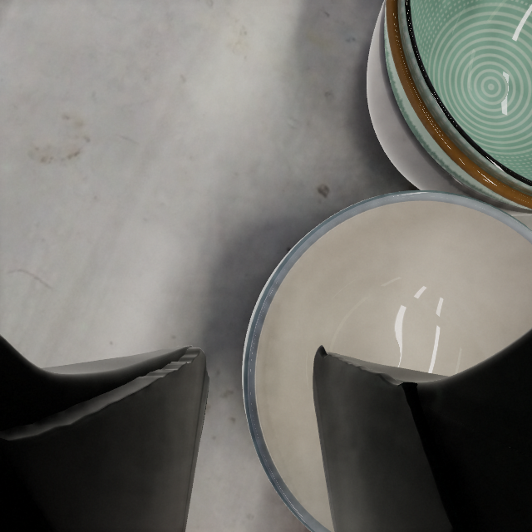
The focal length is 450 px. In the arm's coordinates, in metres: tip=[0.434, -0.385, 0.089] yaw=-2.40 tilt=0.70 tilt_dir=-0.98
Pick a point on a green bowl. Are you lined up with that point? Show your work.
Green bowl: at (458, 160)
Going straight down, the gripper lands at: (253, 338)
Error right in the image: about 0.058 m
Error up in the image: about 0.051 m
Image right, in the arm's axes = (cos(yaw), sin(yaw)) = (cos(-2.40), sin(-2.40)) = (-0.737, -0.675)
Image up, in the arm's axes = (-sin(yaw), cos(yaw)) = (0.675, -0.737)
Move = error right * image right + error up * image up = 0.058 * (-0.737, -0.675) + 0.051 * (0.675, -0.737) = (-0.008, -0.077) m
Target = tip + move = (0.434, -0.385) + (-0.008, -0.077) = (0.426, -0.462) m
Distance to move = sqrt((-0.008)^2 + (-0.077)^2) = 0.077 m
Lined up (within 0.02 m)? 0.077 >= 0.02, so no
